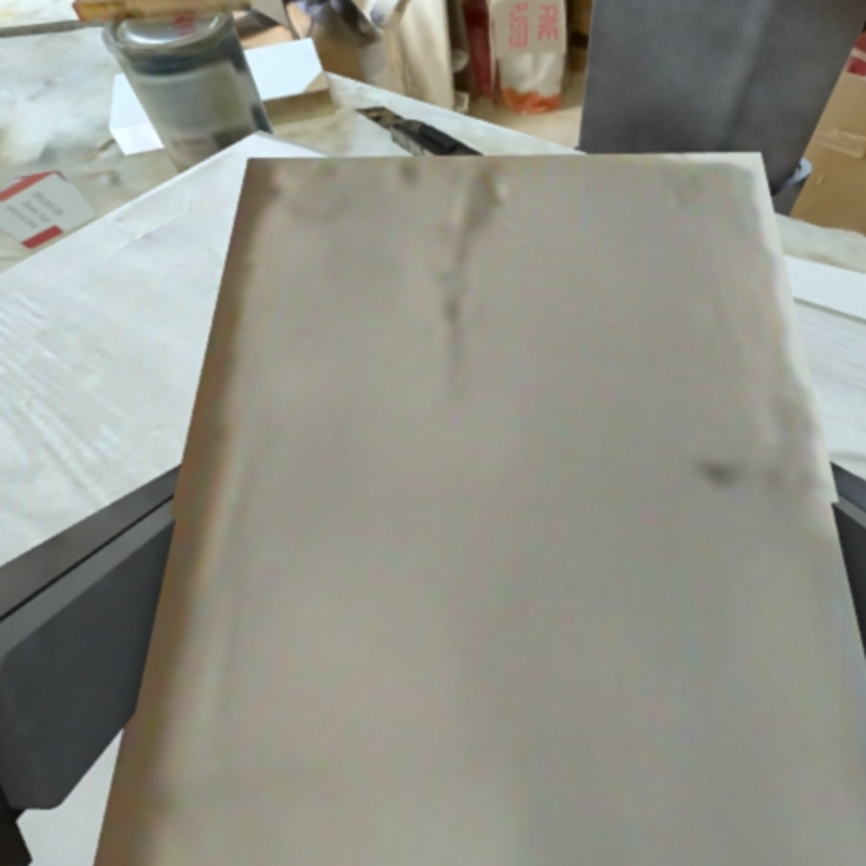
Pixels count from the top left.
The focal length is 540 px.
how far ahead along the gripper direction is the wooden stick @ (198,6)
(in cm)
28.8
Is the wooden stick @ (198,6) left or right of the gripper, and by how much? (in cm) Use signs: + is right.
-16.8
